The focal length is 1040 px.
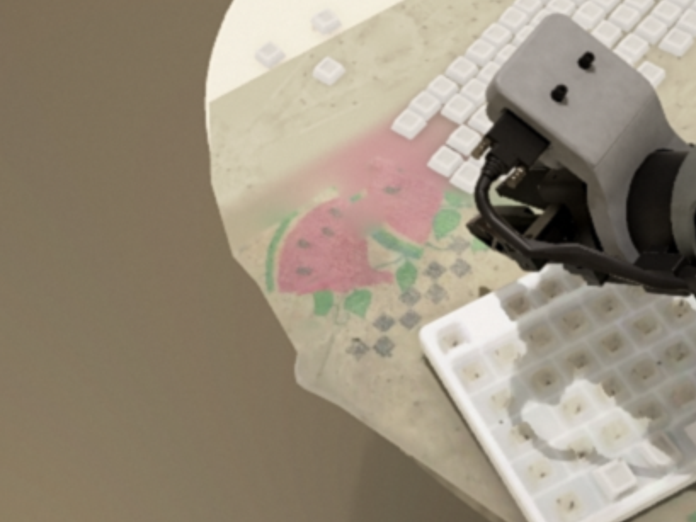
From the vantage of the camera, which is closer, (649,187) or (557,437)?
(649,187)

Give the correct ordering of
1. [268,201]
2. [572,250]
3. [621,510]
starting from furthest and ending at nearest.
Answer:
[268,201] > [621,510] > [572,250]

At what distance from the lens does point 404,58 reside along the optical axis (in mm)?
677

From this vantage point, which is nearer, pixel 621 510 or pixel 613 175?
pixel 613 175

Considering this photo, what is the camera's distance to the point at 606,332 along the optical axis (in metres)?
0.527

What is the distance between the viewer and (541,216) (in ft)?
1.486

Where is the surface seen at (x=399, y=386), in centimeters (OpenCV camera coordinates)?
(2.6, 6.5, 53.9)

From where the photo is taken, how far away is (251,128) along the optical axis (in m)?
0.657

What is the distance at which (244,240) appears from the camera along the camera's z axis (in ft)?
1.989

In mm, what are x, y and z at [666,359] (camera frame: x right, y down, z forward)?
(157, 49, 517)

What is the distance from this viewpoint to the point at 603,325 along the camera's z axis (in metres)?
0.529

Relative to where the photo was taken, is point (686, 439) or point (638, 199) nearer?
point (638, 199)

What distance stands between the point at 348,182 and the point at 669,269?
0.847ft

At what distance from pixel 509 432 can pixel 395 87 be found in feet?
0.839

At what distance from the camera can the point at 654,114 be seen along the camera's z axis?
43.0 cm

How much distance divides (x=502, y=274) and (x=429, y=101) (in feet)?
0.435

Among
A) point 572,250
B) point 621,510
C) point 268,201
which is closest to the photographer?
point 572,250

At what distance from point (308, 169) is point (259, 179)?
31 millimetres

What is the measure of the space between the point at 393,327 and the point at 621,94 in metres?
0.192

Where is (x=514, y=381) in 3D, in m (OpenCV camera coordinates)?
(0.083, 0.060, 0.517)

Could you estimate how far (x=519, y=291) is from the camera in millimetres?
538

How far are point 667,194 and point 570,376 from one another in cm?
13.5

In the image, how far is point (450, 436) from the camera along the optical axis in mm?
520
